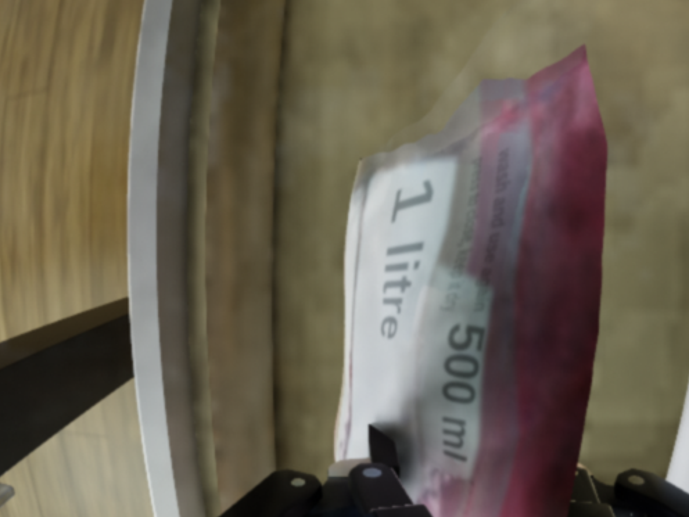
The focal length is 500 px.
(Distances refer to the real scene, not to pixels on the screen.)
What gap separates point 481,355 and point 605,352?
0.354m

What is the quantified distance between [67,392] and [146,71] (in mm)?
358

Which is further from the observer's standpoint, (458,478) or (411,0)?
(411,0)

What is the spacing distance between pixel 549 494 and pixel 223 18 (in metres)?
0.245

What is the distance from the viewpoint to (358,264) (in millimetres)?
159

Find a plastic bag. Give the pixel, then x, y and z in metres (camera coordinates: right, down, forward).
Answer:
(496, 149), at (0.034, -0.026, 0.109)

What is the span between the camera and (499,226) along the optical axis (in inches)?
4.25

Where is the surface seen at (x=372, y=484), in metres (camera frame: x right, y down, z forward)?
(0.006, 0.052, 0.106)

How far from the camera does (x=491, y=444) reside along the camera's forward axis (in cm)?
10.4

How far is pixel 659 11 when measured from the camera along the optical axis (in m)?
0.371

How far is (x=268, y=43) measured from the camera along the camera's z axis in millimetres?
338

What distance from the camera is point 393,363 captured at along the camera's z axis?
0.136 metres

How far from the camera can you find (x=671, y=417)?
1.293 ft

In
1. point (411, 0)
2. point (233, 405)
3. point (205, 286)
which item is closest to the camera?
point (205, 286)

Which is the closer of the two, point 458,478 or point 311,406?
point 458,478

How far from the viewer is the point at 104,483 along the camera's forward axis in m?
0.946

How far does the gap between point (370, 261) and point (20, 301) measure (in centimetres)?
105.7

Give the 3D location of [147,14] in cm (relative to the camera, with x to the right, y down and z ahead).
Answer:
(-8.5, -10.8, 18.8)
